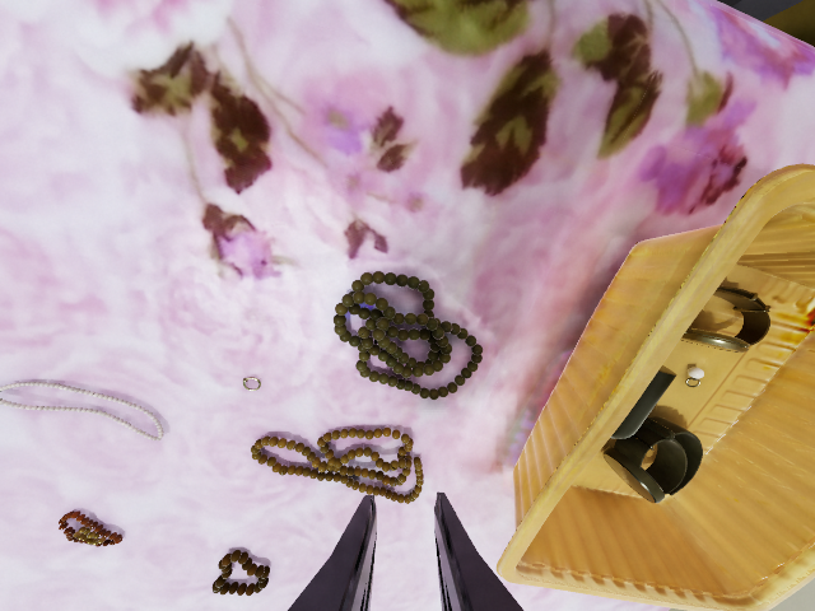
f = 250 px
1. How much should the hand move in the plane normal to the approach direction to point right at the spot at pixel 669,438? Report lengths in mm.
192 mm to the right and 20 mm down.
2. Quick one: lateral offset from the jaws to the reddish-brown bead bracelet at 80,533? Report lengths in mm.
294 mm to the left.
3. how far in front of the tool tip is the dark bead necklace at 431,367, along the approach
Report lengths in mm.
78 mm.
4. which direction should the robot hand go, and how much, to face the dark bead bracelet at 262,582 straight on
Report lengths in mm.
155 mm to the left and 231 mm down.
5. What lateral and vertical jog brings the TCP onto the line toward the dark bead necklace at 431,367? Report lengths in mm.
17 mm to the right and 32 mm up.
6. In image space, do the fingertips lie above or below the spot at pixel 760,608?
Above.
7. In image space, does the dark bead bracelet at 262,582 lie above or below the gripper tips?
Below.
